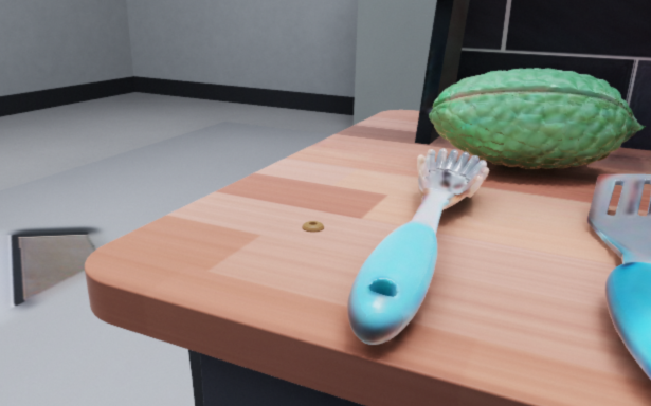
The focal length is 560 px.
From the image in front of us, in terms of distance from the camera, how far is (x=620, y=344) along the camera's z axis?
12.8 centimetres

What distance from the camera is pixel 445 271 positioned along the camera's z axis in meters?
0.162

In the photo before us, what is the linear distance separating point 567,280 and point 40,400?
93.6cm

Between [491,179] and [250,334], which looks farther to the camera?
[491,179]

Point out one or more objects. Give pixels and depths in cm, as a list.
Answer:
- pasta spoon (386, 276): 12.9 cm
- green bitter melon (477, 106): 23.8 cm

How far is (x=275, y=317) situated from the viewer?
13.6cm

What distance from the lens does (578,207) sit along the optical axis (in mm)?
214

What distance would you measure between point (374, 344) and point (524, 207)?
117 mm

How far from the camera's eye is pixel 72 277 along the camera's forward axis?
1266 mm

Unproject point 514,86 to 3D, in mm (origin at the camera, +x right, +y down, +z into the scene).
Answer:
(80, -49, 235)

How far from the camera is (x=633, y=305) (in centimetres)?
12.2

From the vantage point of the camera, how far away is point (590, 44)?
29.8cm

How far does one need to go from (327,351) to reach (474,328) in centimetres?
3.6

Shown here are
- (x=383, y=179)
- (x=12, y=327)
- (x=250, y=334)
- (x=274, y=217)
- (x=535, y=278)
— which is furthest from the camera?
(x=12, y=327)

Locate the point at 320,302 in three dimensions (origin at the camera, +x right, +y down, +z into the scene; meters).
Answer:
(-0.001, 0.026, 0.143)

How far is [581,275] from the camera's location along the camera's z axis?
0.160 metres

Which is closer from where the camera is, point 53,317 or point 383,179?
point 383,179

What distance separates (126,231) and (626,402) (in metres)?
1.538
